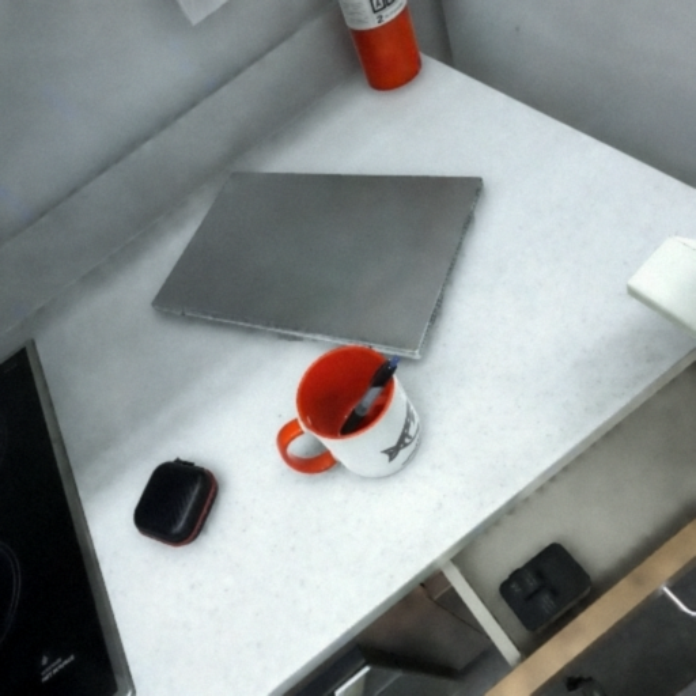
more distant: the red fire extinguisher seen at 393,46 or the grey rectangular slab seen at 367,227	The red fire extinguisher
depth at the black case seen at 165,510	516 mm
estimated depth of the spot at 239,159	825 mm
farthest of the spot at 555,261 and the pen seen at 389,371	The spot at 555,261
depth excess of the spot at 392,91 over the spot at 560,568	264 mm
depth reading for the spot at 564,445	457 mm
